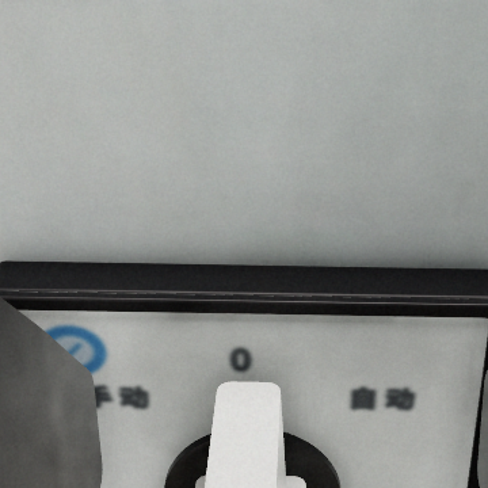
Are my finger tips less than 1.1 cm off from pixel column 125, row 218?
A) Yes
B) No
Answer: B) No
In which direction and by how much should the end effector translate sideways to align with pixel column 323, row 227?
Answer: right by 0.3 cm
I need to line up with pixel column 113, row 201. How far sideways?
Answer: left by 1.7 cm
